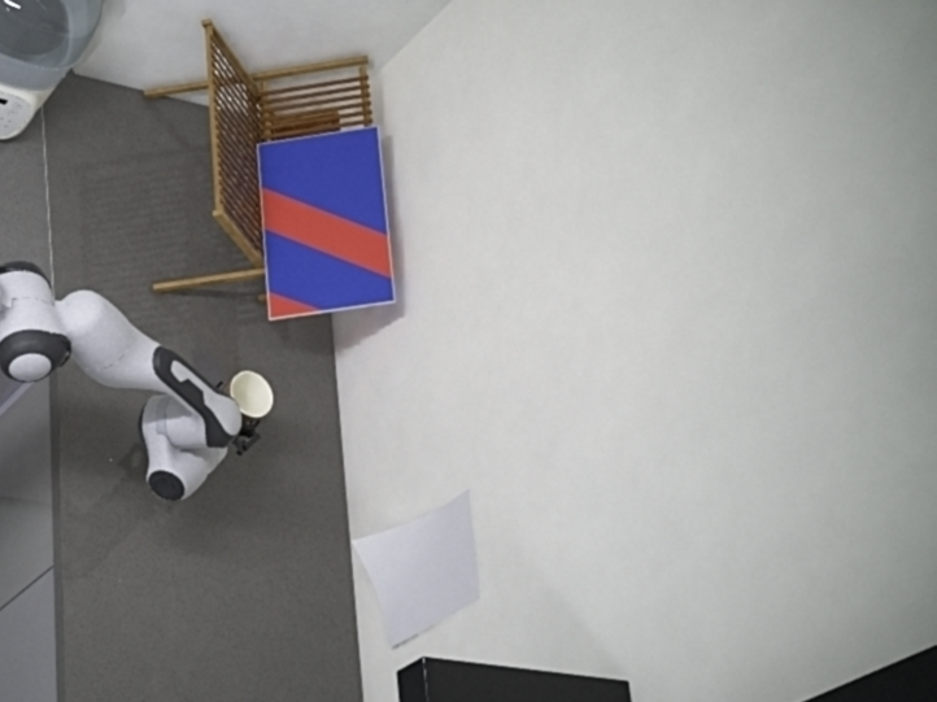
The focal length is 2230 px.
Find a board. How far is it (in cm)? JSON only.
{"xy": [338, 265], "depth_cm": 424.1}
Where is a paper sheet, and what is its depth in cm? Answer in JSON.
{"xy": [427, 575], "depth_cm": 404.4}
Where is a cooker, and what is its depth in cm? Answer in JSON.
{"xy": [12, 109], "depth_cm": 416.8}
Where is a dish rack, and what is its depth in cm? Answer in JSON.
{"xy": [312, 118], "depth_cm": 456.4}
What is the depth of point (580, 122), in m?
3.84
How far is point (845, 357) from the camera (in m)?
3.17
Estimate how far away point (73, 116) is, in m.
4.39
